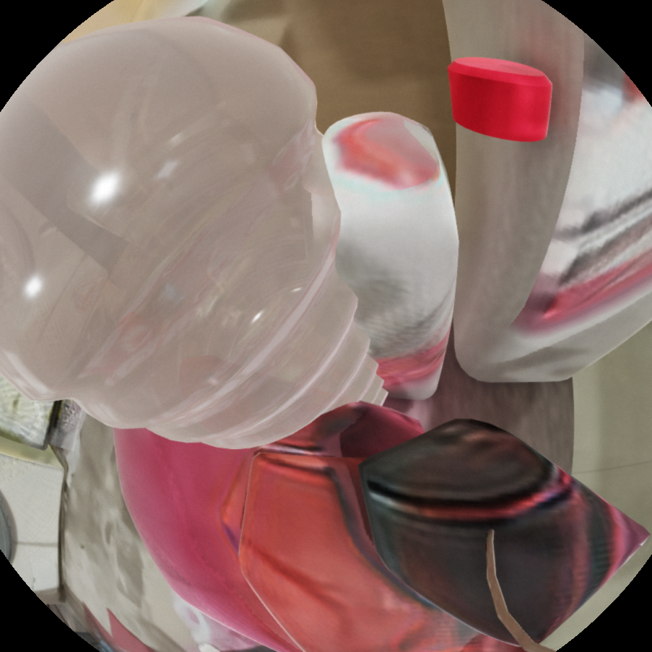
Not the pixel distance, the real one: how far is the spot at pixel (515, 254) from the spot at pixel (388, 155)?
A) 7.1 inches
B) 24.7 inches
C) 3.8 inches
D) 13.3 inches
=> C) 3.8 inches
Not the pixel distance, the real one: how far is the white bottle at (416, 237) from the large translucent bottle at (208, 262)?
A) 9.9 inches
B) 3.7 inches
C) 6.0 inches
=> B) 3.7 inches
Not the pixel distance, the real one: how far is the spot at pixel (441, 227) from the spot at pixel (513, 318)?
A) 1.1 inches
B) 4.2 inches
C) 2.1 inches
D) 0.5 inches
=> B) 4.2 inches
Not the pixel distance, the real one: how far is the spot at pixel (378, 198) from the spot at pixel (616, 268)?
A) 5.6 inches
B) 3.2 inches
=> A) 5.6 inches
